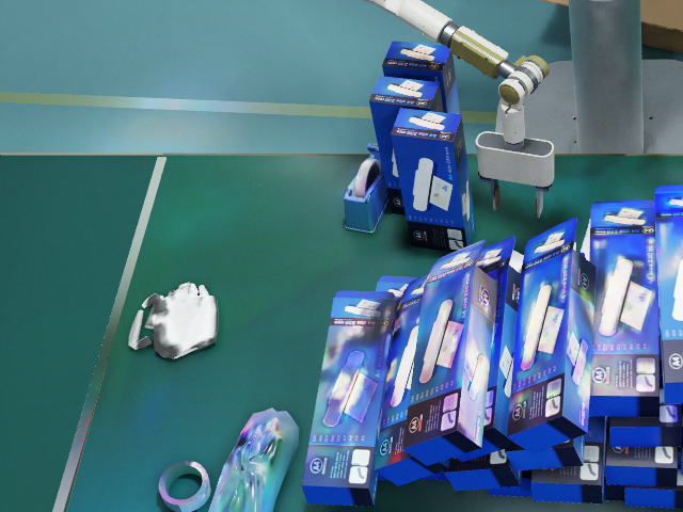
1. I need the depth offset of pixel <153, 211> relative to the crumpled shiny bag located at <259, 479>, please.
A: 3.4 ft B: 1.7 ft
B: 1.7 ft
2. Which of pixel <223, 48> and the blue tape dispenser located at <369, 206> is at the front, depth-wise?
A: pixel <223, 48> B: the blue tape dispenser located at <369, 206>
B: the blue tape dispenser located at <369, 206>
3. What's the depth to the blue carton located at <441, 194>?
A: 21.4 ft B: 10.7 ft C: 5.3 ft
B: 10.7 ft
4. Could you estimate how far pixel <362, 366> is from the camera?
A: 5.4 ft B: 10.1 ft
B: 10.1 ft
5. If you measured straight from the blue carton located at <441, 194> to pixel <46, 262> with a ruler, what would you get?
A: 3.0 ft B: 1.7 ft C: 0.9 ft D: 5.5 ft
A: 3.0 ft
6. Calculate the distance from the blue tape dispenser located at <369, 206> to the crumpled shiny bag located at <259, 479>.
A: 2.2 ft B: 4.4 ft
A: 2.2 ft
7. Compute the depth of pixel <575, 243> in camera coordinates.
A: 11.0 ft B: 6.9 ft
A: 11.0 ft
